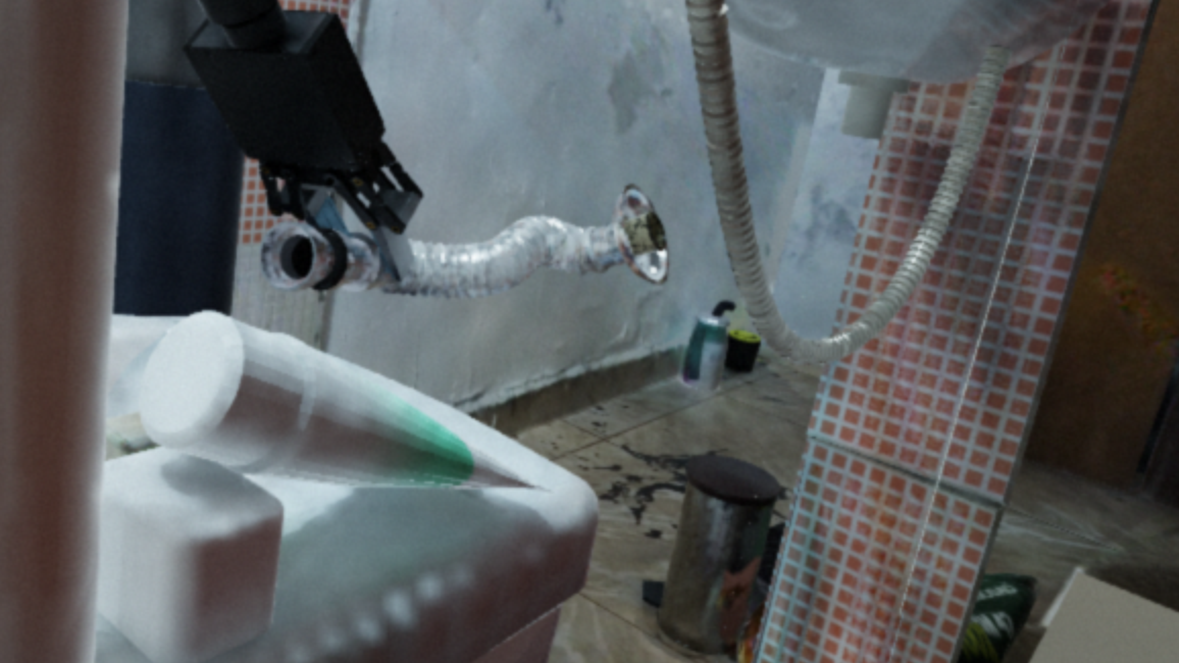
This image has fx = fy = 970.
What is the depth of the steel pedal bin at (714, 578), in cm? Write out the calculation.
True size ≈ 31.7 cm
Edges: (679, 644), (743, 461)
Size in the image = √((743 - 679)² + (644 - 461)²) = 194 px
Distance = focal length × true size / size in the image = 970 × 31.7 / 194 = 158.5 cm
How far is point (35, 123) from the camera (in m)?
0.151
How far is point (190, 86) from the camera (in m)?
0.793
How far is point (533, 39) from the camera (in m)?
1.960
